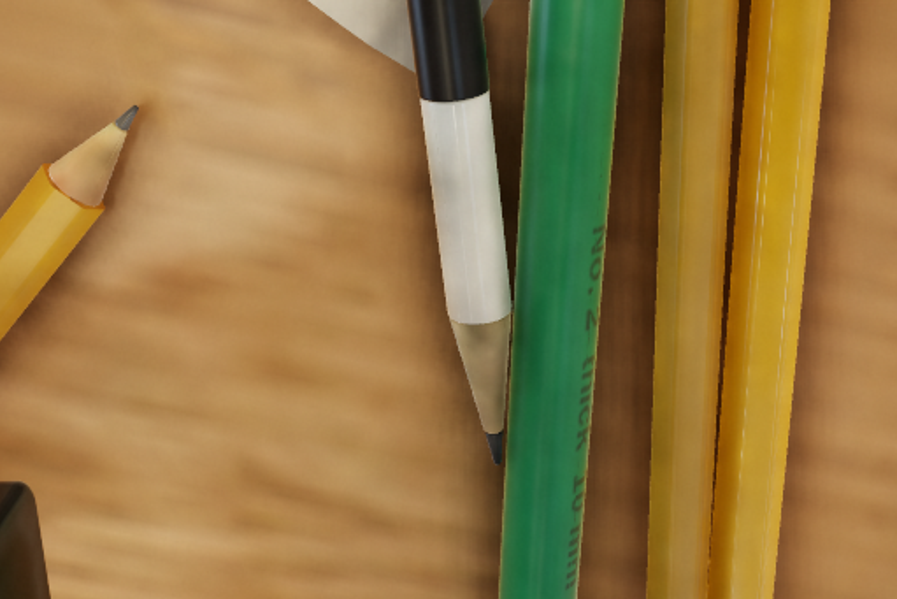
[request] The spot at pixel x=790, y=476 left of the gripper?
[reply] No.
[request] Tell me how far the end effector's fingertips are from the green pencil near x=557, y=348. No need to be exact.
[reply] 5 cm.
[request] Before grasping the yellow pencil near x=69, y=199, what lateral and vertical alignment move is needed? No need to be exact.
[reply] 4 cm left, 1 cm up.
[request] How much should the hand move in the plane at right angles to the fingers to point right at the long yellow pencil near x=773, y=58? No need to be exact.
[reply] 3 cm right, 3 cm up.
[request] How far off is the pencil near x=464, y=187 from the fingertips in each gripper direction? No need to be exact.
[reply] 0 cm left, 2 cm up, 5 cm forward.
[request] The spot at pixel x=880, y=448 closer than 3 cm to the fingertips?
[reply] No.
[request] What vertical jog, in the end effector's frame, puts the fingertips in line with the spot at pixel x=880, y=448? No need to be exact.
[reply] 2 cm down.
